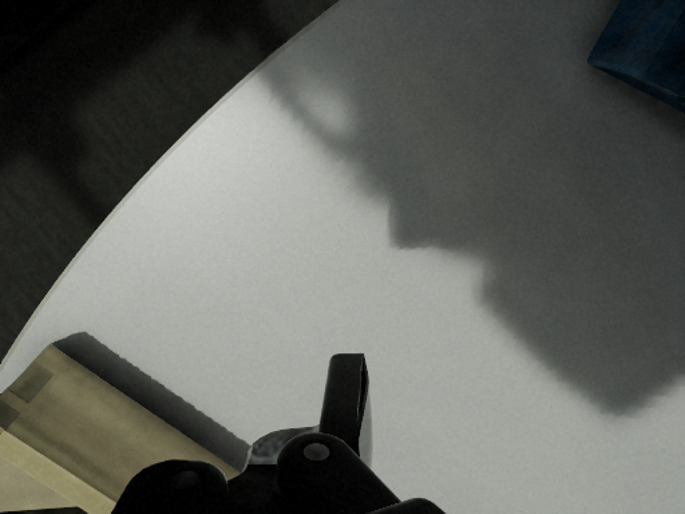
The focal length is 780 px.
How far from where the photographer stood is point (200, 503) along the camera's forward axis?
106mm

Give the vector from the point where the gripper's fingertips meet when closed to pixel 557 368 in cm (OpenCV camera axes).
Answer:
(3.4, 1.4, 10.4)

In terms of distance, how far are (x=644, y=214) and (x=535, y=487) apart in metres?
0.107

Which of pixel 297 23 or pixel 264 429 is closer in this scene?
pixel 264 429

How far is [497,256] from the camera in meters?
0.261

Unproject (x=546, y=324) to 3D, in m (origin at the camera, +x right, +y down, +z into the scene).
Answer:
(0.070, 0.023, 0.268)

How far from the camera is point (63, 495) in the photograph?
232 millimetres

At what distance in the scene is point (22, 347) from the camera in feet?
0.906

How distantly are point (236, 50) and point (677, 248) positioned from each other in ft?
2.541

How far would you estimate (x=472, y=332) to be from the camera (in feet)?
0.883

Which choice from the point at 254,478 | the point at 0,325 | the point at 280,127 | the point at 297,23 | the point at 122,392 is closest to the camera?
the point at 254,478

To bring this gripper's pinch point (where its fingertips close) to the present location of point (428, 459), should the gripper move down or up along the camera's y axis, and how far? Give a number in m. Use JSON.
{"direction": "down", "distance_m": 0.048}

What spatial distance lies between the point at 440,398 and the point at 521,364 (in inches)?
1.20

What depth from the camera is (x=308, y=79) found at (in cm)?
24.6

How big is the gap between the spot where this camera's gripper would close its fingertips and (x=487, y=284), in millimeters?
97

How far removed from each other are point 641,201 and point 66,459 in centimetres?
19.7

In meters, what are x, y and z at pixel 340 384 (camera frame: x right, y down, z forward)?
(0.000, 0.024, 0.144)

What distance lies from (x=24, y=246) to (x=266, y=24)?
1.430 ft

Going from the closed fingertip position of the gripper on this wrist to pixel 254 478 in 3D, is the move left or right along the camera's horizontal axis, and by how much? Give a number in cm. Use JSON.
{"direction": "left", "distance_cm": 5.4}

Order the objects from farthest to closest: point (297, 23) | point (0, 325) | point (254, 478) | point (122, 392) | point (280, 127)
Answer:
point (0, 325), point (297, 23), point (122, 392), point (280, 127), point (254, 478)

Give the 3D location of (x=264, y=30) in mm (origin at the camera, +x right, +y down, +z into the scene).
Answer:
(-95, -274, 942)

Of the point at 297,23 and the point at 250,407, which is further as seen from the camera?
the point at 297,23

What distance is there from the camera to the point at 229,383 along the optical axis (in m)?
0.278

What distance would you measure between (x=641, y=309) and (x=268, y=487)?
18.5 cm

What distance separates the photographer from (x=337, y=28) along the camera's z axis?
0.790 feet

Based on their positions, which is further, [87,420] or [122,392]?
[122,392]

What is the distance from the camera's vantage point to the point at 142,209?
0.260 metres
